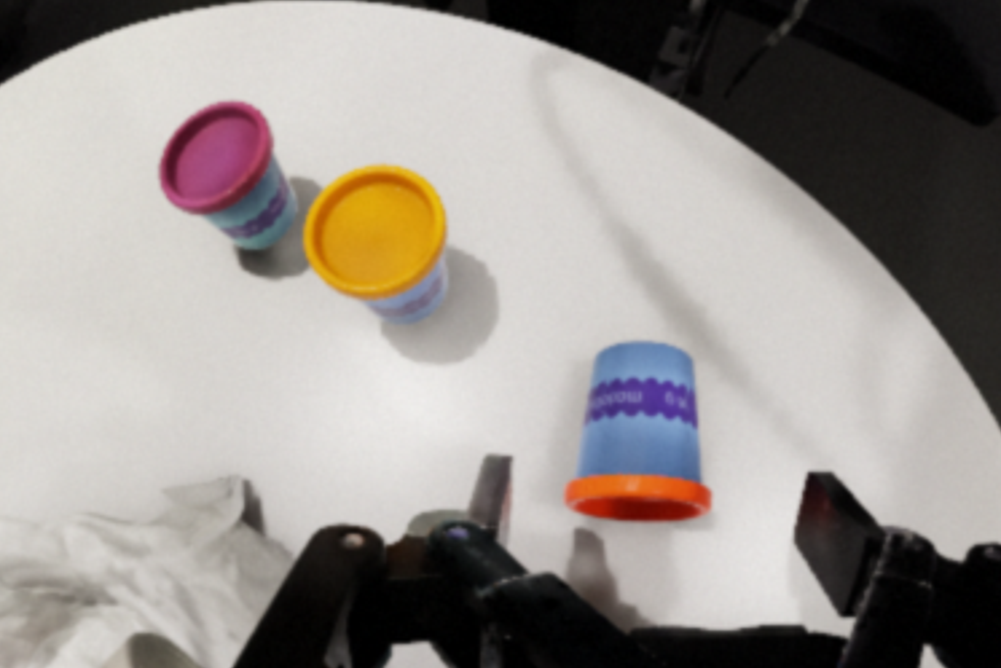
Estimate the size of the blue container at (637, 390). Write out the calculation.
Physical size ≈ 3.9 cm
Edge pixels: (585, 409), (697, 412)
Size in pixels = √((697 - 585)² + (412 - 409)²) = 112 px
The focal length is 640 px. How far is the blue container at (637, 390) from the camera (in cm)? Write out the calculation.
Distance = focal length × physical size / size in pixels = 640 × 3.9 / 112 = 22.3 cm
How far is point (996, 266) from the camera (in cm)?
107.1
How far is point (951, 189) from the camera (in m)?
1.116
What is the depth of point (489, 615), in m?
0.091
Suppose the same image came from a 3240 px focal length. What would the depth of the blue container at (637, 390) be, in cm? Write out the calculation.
Distance = focal length × physical size / size in pixels = 3240 × 3.9 / 112 = 112.8 cm
